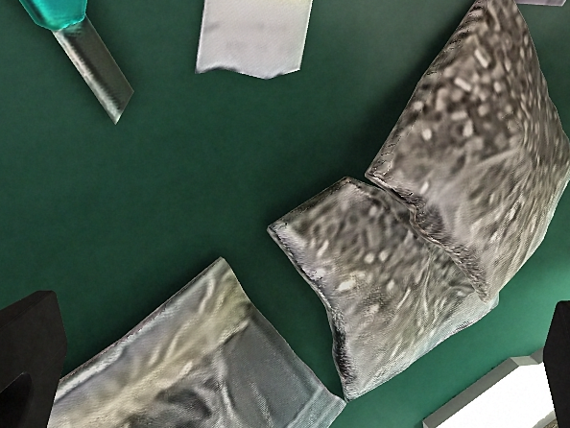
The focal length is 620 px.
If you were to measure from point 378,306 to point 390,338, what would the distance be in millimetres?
48

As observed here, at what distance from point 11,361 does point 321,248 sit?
0.302m

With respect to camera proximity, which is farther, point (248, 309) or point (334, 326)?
point (334, 326)

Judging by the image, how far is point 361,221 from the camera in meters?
0.392

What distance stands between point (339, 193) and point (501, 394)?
40.8cm

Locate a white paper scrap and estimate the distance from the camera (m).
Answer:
[246,11], 0.306 m

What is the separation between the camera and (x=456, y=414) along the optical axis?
0.639m

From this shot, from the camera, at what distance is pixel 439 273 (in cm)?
47.2

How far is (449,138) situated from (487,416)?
43.1 cm

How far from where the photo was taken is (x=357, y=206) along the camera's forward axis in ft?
1.279

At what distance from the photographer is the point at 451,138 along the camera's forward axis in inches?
14.36

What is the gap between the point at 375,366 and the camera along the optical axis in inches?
19.50

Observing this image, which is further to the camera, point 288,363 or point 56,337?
point 288,363

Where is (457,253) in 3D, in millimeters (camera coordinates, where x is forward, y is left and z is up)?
(412, -115, -26)

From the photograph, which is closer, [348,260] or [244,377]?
[348,260]

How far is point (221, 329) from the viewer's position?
0.393m

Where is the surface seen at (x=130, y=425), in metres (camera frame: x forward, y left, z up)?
(0.411, 0.100, -0.137)

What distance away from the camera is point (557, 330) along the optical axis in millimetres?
109
